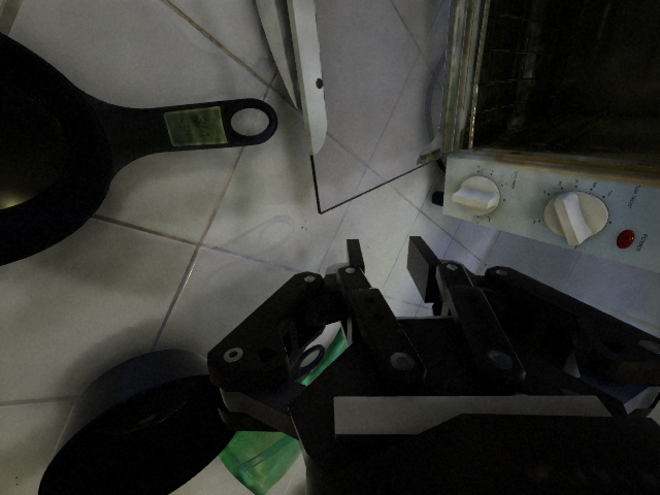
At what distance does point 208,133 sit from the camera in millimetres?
137

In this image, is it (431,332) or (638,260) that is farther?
(638,260)

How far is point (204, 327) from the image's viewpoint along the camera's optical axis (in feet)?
0.693

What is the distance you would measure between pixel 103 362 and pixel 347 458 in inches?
7.23

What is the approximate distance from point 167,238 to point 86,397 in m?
0.097

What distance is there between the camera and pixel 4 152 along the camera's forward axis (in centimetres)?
12.1

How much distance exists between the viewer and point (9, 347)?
14.5cm

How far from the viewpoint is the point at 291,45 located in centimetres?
16.1

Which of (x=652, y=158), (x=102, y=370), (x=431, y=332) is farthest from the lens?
(x=652, y=158)

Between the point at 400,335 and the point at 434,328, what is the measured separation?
0.019 m

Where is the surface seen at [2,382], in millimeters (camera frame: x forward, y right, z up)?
(148, -169, -69)

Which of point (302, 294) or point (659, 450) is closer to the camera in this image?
point (659, 450)

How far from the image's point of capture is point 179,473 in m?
0.189

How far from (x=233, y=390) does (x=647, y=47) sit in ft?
1.560

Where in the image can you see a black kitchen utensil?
(55, 124)

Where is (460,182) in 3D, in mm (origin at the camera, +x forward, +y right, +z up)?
(290, 132, 66)

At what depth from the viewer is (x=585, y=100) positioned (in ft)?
1.124

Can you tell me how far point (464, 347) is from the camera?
8.4cm
